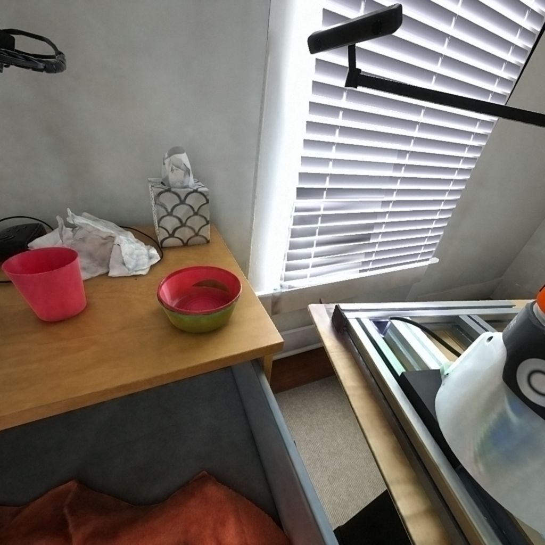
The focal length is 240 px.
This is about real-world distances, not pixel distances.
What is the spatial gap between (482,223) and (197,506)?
1791 mm

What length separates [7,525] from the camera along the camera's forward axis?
314 mm

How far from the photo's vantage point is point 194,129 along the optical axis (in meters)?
0.614

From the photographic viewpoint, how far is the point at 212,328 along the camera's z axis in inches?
13.88

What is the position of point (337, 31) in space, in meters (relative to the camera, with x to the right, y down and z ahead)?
(0.114, -0.421, 0.423)

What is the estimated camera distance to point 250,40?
0.564 metres

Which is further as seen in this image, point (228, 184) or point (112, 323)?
point (228, 184)

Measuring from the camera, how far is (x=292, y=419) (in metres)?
0.985

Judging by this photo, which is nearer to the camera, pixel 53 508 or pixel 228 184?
pixel 53 508

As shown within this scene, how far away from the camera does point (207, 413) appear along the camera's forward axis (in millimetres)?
473

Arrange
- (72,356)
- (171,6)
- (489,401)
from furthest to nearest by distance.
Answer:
(171,6) > (72,356) > (489,401)

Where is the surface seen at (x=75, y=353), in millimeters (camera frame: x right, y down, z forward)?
(-244, 100, 300)

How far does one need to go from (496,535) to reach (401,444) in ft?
0.291

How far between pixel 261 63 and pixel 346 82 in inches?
9.84

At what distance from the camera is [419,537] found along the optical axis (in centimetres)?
21.9

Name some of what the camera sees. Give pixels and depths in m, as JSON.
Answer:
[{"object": "red bowl", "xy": [180, 294], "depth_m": 0.404}, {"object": "red cup", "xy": [52, 280], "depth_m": 0.306}, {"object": "patterned tissue box", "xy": [171, 210], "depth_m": 0.522}, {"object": "white crumpled tissues", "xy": [118, 263], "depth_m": 0.454}]

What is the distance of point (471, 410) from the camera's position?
0.225 m

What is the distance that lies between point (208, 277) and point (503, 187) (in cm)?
165.8
